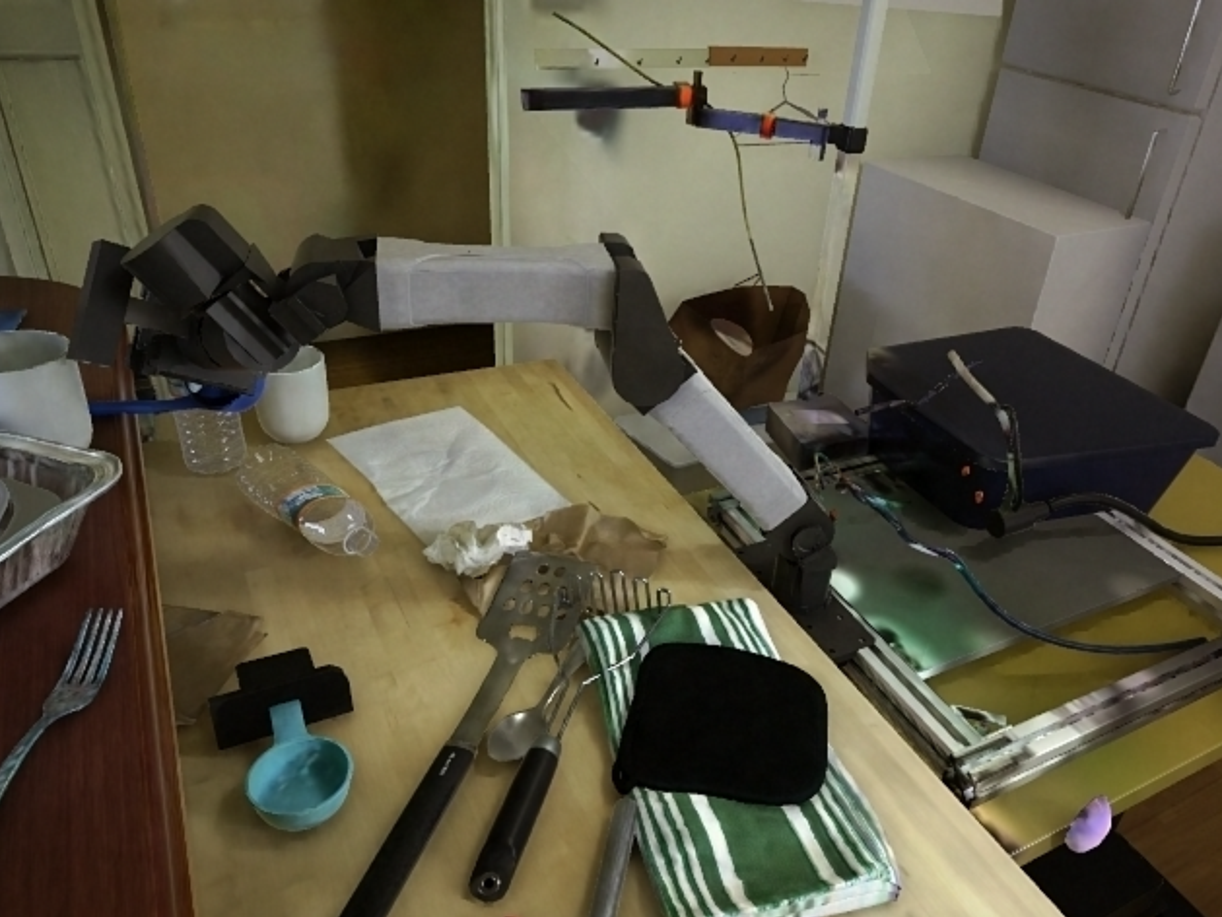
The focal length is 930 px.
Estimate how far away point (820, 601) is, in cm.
100.0
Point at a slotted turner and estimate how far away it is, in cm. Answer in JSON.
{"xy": [381, 886], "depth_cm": 60.7}
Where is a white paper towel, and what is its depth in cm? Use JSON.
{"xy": [416, 475], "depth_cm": 107.2}
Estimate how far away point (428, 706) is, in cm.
78.2
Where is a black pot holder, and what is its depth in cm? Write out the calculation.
Pixel: (778, 731)
Edges: (627, 715), (827, 731)
Size in the image = sqrt((827 - 627)**2 + (731 - 715)**2) = 201 px
True size ~ 16.6 cm
Depth = focal length * true size / size in the image = 930 * 16.6 / 201 = 76.8 cm
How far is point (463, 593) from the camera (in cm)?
90.8
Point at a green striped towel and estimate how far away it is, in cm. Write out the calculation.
Pixel: (745, 844)
Edges: (647, 871), (881, 822)
Size in the image = sqrt((881 - 647)**2 + (871 - 822)**2) = 239 px
True size ~ 17.9 cm
Depth = focal length * true size / size in the image = 930 * 17.9 / 239 = 69.7 cm
